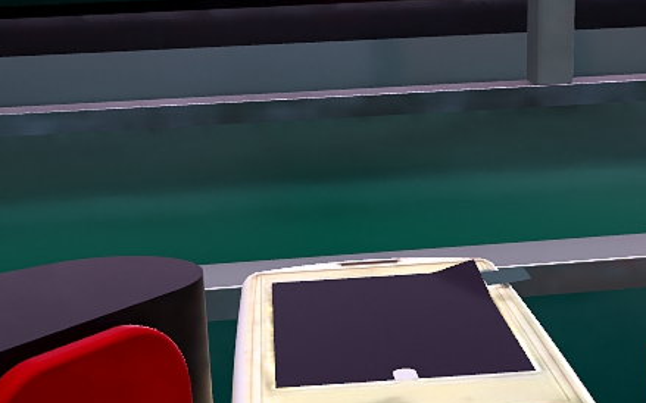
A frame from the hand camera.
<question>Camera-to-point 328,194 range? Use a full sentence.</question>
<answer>The image puts point 328,194 at a depth of 58.7 cm.</answer>
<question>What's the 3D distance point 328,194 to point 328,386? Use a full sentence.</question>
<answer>The distance from point 328,194 to point 328,386 is 41.3 cm.</answer>
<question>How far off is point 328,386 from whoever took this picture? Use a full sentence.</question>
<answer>From where the picture was taken, point 328,386 is about 17.6 cm away.</answer>
